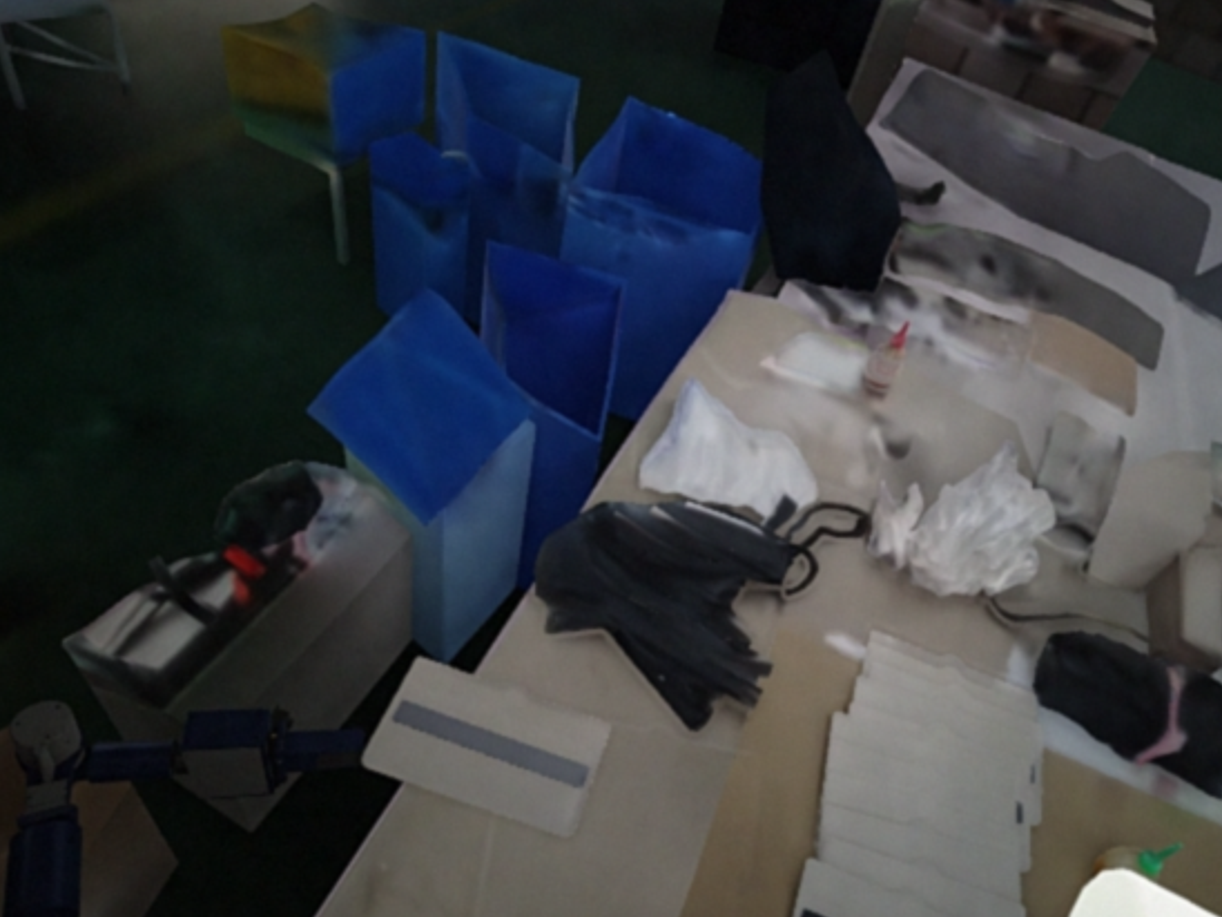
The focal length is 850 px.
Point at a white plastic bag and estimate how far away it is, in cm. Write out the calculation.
Location: (745, 460)
Endpoints: (664, 430), (806, 505)
Size in pixels = sqrt((806 - 664)**2 + (505 - 430)**2) = 161 px
Real size ~ 28.0 cm
Depth = focal length * real size / size in pixels = 850 * 28.0 / 161 = 147.8 cm
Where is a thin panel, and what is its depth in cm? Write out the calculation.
Location: (435, 728)
Endpoints: (390, 706), (592, 778)
Size in pixels = sqrt((592 - 390)**2 + (778 - 706)**2) = 214 px
Real size ~ 27.9 cm
Depth = focal length * real size / size in pixels = 850 * 27.9 / 214 = 110.8 cm
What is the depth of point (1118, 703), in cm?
133.2
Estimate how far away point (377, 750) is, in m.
1.068
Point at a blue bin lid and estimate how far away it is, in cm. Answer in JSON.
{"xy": [389, 413], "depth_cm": 162.0}
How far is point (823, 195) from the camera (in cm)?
212.7
